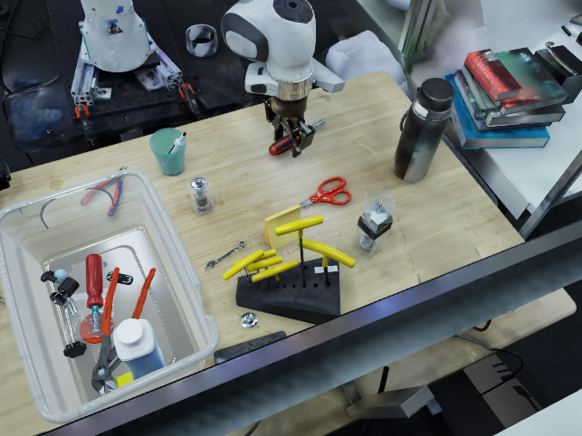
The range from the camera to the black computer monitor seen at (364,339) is 44.8 cm.
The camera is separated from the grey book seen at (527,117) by 116.8 cm.
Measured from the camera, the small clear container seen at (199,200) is 102.6 cm away.
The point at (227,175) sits 112.8 cm from the camera.
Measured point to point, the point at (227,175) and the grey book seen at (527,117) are 69.3 cm apart.
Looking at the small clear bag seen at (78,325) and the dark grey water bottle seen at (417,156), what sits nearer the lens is the small clear bag.
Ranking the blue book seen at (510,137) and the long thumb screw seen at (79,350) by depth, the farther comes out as the blue book.
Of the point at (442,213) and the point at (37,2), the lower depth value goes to the point at (442,213).
